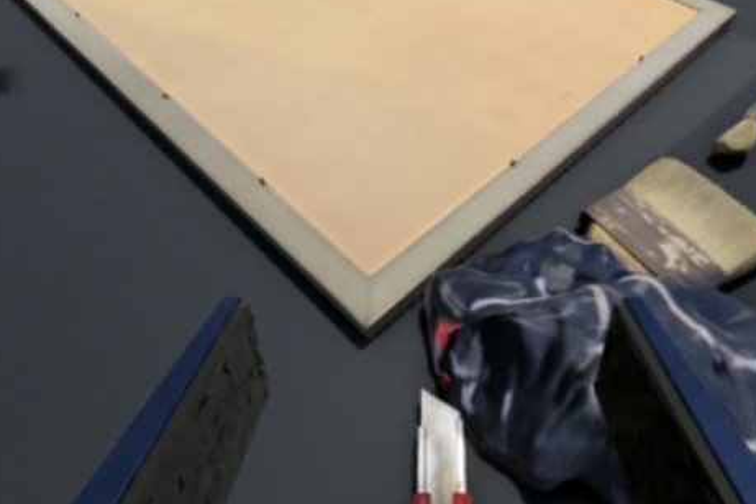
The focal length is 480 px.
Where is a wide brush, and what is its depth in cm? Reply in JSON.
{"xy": [650, 219], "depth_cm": 26.3}
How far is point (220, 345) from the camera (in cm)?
8.8
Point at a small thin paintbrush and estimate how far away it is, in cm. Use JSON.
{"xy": [745, 137], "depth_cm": 29.4}
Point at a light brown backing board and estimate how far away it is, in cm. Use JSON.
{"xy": [320, 22], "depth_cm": 37.4}
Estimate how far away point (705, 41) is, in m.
0.363
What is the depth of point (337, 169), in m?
0.289
